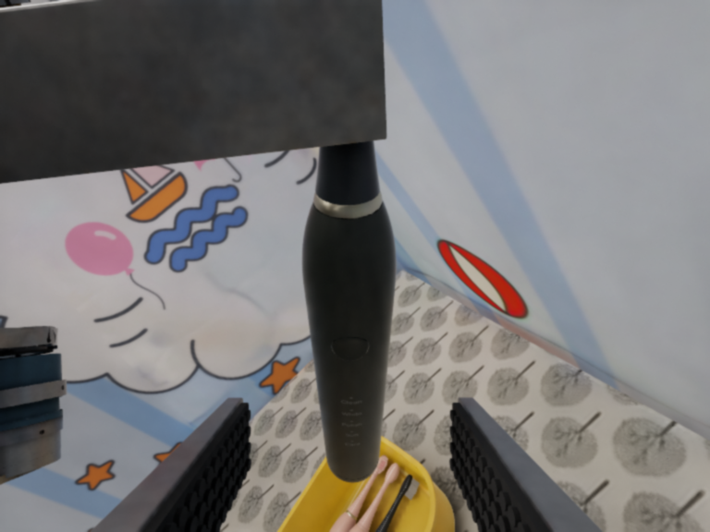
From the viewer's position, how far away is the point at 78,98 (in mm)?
51

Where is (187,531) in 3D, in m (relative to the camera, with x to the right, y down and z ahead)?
(-0.031, 0.049, 0.066)

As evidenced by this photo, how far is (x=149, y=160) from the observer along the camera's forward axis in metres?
0.06

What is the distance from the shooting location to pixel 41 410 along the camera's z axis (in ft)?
1.16

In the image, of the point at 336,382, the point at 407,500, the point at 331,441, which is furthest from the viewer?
the point at 407,500

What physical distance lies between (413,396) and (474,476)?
1.476ft

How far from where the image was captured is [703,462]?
0.29 metres

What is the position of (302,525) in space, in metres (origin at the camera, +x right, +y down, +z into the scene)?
(-0.061, 0.304, 0.419)

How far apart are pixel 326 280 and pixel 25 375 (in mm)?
427

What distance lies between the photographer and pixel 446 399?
0.47 metres

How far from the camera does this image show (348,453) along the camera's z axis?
0.445ft

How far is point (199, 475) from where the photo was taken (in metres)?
0.07

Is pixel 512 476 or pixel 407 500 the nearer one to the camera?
pixel 512 476

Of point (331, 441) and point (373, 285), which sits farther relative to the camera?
point (331, 441)

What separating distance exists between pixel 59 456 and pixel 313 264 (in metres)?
0.46

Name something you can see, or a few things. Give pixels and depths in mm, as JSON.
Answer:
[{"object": "black toothbrush", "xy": [345, 314], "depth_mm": 85}]

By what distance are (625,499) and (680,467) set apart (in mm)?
52

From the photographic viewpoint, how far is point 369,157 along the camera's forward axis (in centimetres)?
6.9
